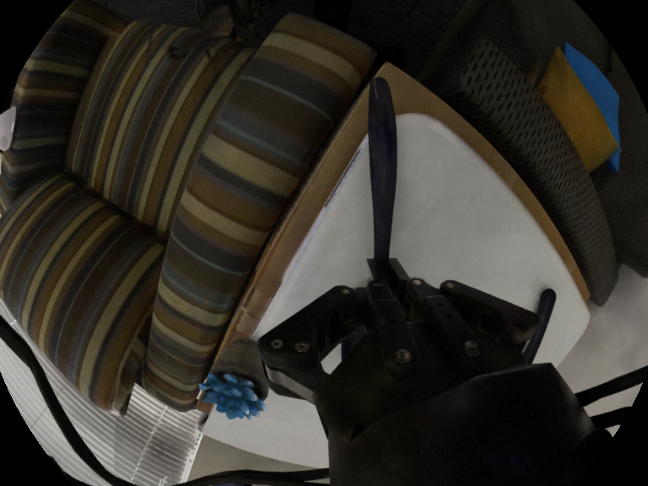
From the look of it, the dark spoon @ <382, 213> is 5.9 inches from the camera.
The depth of the surface at <412, 95> is 7.5 inches.
The surface at <440, 483> is at a depth of 0.8 inches.
The blue succulent @ <242, 382> appears at a camera distance of 6.8 inches.
Between the surface at <453, 294> and the surface at <303, 389>, the lens is nearest to the surface at <303, 389>.
The additional distance from the camera to the surface at <513, 58>, beyond the surface at <218, 389>, is 5.2 inches.
